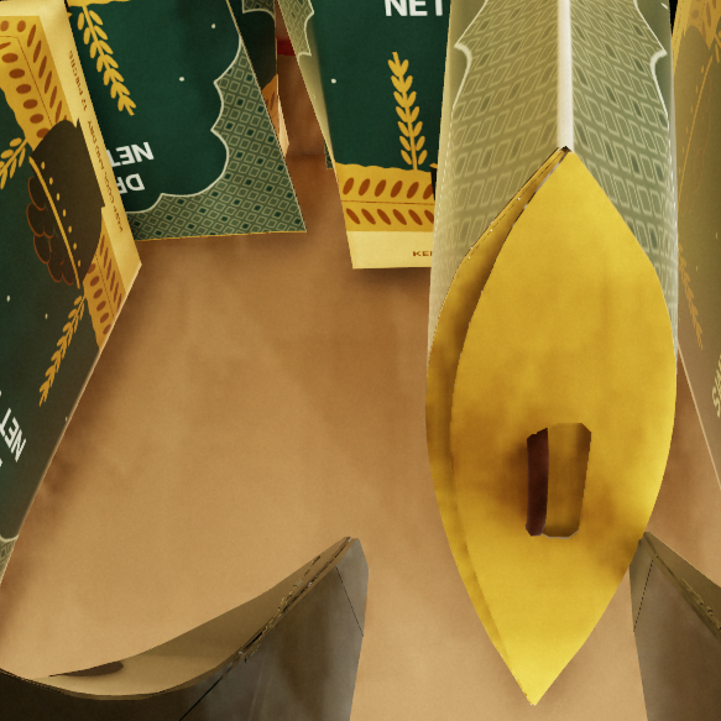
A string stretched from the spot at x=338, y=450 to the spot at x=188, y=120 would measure 112 millimetres.
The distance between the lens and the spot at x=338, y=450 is 233 millimetres.
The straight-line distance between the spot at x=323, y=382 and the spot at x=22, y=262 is 101 millimetres.
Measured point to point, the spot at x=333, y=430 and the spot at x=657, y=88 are 161 millimetres apart.
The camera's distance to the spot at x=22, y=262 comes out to 197 millimetres.
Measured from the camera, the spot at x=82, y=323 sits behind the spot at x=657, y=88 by 141 millimetres.
